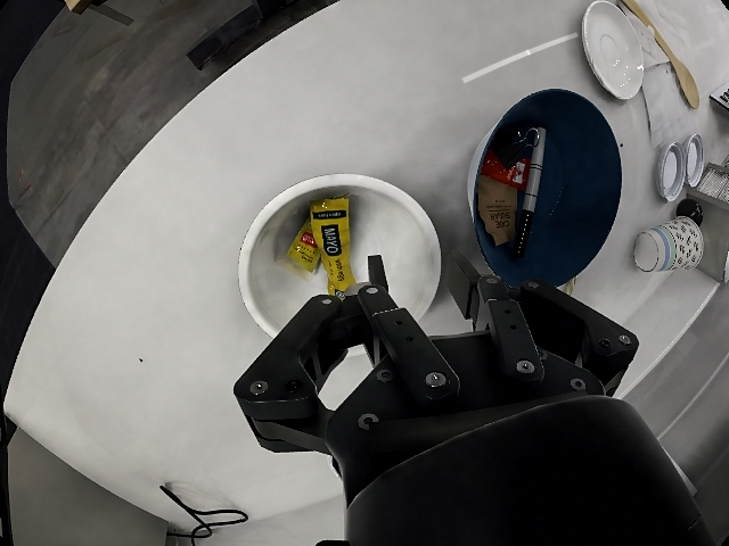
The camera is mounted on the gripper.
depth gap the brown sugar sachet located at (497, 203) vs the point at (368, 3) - 0.08 m
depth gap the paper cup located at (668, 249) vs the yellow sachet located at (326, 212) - 0.06 m
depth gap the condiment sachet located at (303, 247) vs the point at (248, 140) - 0.04 m
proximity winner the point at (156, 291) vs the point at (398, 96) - the point at (398, 96)
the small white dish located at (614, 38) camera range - 0.20 m
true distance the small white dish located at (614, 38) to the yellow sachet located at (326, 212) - 0.39 m
